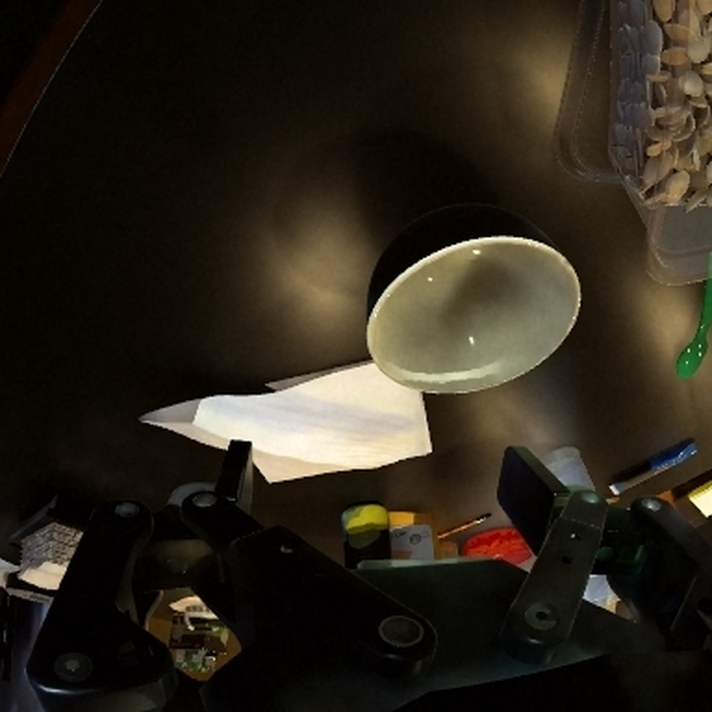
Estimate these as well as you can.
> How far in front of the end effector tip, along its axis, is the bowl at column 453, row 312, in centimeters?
Estimated 12.6 centimeters.
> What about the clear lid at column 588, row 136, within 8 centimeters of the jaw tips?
No.
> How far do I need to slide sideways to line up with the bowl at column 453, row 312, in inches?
Maybe 2.6 inches to the right.
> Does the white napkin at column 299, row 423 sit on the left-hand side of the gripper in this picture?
Yes.
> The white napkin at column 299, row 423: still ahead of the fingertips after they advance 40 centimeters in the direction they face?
No.
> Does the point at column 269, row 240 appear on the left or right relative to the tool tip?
Hmm, left.
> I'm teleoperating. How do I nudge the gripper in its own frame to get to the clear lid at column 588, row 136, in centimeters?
The gripper should go 11.9 centimeters to the right, 13.3 centimeters up and 6.7 centimeters forward.
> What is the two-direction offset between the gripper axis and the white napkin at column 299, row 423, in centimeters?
The sideways and vertical offset from the gripper's axis to the white napkin at column 299, row 423 is 2.9 centimeters to the left and 7.3 centimeters down.
